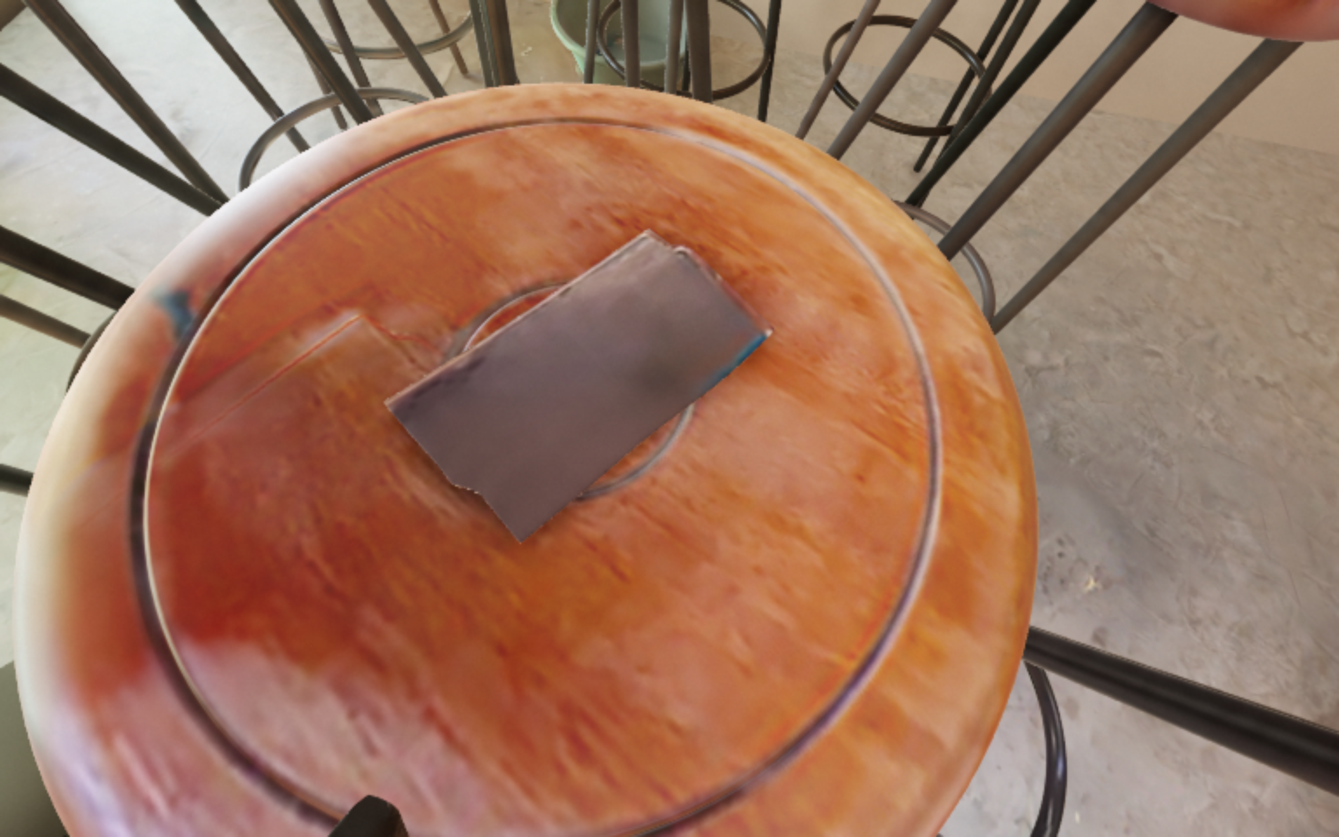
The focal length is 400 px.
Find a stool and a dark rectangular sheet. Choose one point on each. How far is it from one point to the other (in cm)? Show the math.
Stool: at (999, 23), depth: about 88.3 cm
Dark rectangular sheet: at (642, 356), depth: about 14.1 cm
Difference across the image: about 112.1 cm
Depth difference = 88.3 - 14.1 = 74.2 cm
Distance = sqrt(difference across the image^2 + depth difference^2) = sqrt(112.1^2 + 74.2^2) = 134.4 cm
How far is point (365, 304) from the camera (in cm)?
14.7
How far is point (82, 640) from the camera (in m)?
0.103
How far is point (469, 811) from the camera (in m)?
0.096
